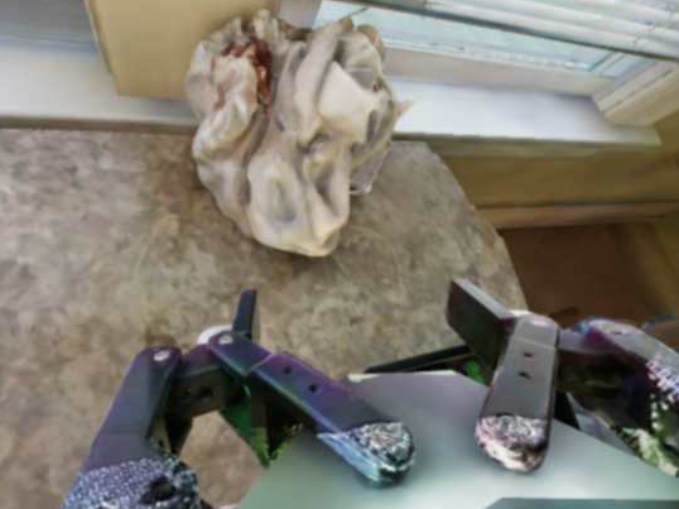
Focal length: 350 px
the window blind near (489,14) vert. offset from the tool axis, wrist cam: up by 7.4 in
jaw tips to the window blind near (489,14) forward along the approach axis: 10.1 in
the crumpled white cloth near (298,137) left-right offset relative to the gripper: left by 0.7 in
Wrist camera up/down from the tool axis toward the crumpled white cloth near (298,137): up
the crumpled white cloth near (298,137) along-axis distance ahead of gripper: 3.8 in
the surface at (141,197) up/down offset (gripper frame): up by 1.0 in
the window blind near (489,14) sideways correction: right by 7.3 in
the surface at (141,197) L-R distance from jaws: left by 5.5 in
